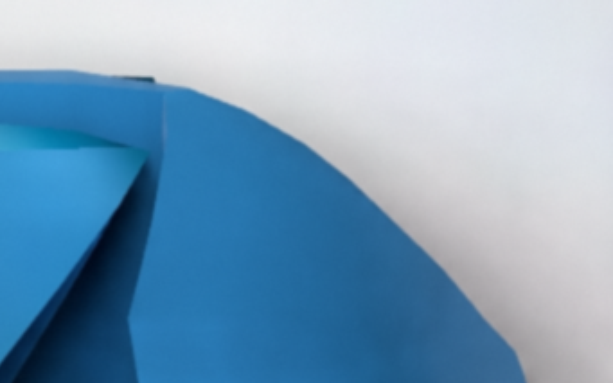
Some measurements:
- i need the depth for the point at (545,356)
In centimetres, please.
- ~14 cm
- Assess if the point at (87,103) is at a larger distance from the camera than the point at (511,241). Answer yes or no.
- no
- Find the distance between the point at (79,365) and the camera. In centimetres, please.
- ~11 cm
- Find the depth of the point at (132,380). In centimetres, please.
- ~11 cm
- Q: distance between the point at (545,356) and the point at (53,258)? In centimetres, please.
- ~5 cm
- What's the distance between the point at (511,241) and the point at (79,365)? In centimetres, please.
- ~4 cm
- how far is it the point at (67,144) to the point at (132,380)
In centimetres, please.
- ~2 cm
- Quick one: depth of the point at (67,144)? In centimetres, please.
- ~10 cm
